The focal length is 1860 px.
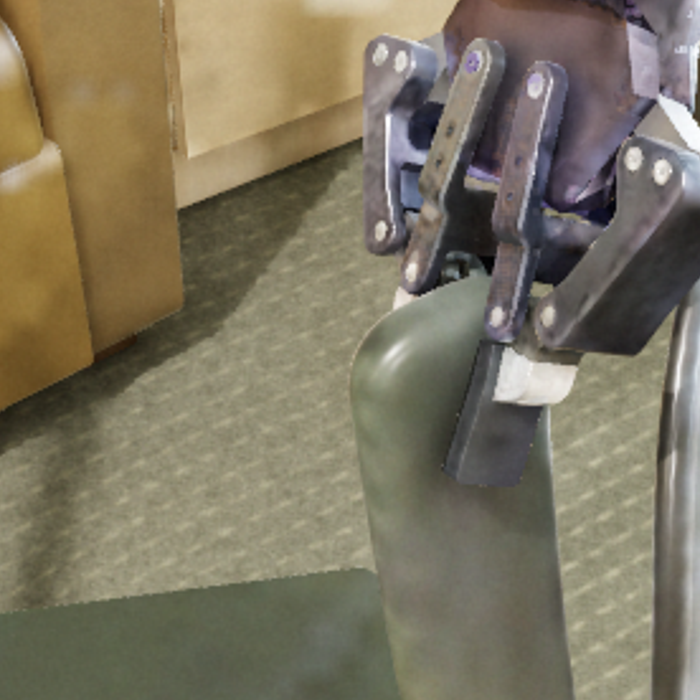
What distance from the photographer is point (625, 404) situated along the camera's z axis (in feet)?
5.318

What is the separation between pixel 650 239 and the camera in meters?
0.420

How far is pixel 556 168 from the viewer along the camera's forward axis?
451mm

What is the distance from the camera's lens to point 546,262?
18.21 inches

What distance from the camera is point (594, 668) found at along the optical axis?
144.6cm

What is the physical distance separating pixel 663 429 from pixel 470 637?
3.11 inches

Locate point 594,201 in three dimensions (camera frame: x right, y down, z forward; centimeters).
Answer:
(6.0, -3.6, 45.7)

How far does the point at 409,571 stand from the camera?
0.495 m

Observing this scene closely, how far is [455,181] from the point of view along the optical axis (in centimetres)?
47.6

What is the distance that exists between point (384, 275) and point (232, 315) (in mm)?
145

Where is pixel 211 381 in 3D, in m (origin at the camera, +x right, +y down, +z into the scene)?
(-0.119, 0.028, 1.637)

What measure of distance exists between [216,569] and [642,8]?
1.122 metres

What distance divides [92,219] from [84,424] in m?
0.228

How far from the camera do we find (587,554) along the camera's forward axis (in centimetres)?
151.7

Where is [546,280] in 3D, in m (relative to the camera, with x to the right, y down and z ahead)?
(0.050, -0.018, 0.471)

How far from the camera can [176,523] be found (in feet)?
5.047
